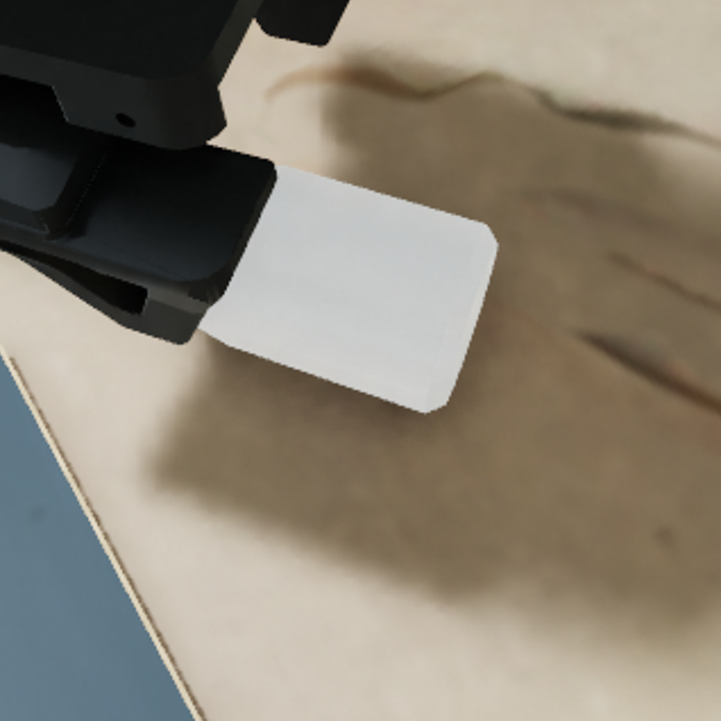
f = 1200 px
Q: Give the depth of the spot at <103, 683> relative to the camera. Roughly is fine.
A: 0.23 meters
Q: What distance separates the spot at <75, 105> from the camera? Roughly is fine.
A: 0.13 meters
Q: Can you tell me which is farther away, the spot at <452, 234> or the spot at <166, 264>?
A: the spot at <452, 234>
Q: The spot at <280, 26> further away than the spot at <69, 73>?
A: yep
Q: How far is the spot at <103, 683> to the spot at <452, 234>? Roughly is fine.
A: 0.11 meters
Q: What is the true 3D distance from the spot at <280, 26> to the spot at <166, 264>? Roughly is fine.
A: 0.12 meters
